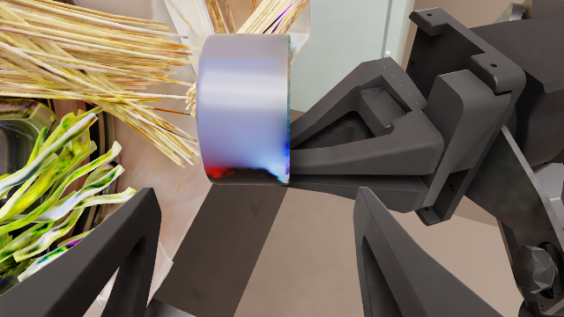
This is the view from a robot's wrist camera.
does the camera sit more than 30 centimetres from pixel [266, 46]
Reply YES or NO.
NO
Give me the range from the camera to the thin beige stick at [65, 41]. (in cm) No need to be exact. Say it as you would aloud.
twenty-five centimetres
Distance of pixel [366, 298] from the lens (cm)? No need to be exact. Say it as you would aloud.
eleven centimetres
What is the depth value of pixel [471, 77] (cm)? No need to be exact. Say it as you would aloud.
fifteen centimetres
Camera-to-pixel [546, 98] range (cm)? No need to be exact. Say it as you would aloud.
sixteen centimetres
